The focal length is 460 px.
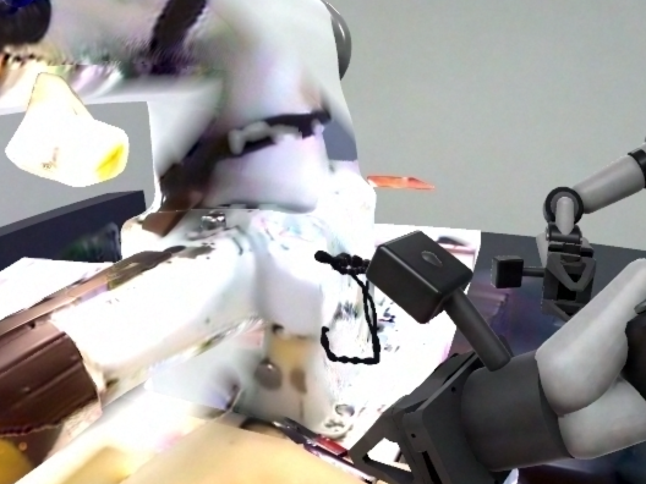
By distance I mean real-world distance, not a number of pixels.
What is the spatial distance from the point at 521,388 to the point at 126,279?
227mm

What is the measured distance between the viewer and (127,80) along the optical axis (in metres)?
0.242

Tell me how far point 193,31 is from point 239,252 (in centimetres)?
15.6

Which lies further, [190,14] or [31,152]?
[190,14]

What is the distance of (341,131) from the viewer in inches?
16.71

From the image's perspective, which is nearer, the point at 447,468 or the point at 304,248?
the point at 447,468

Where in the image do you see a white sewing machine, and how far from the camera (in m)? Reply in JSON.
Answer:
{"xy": [248, 186], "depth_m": 0.382}

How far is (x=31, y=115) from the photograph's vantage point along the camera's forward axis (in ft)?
0.499

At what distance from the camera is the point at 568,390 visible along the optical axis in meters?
0.174

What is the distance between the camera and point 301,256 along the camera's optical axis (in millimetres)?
340

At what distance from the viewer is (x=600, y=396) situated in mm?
174

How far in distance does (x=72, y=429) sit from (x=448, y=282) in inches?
7.84

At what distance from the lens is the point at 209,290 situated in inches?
11.61

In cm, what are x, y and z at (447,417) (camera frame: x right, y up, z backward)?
(6.1, -8.1, -20.4)

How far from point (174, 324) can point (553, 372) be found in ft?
0.691

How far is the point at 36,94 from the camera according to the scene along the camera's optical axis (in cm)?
16.4

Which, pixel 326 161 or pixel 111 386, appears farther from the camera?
pixel 326 161

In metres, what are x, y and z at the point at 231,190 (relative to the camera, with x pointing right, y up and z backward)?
(-0.076, 0.045, -0.387)
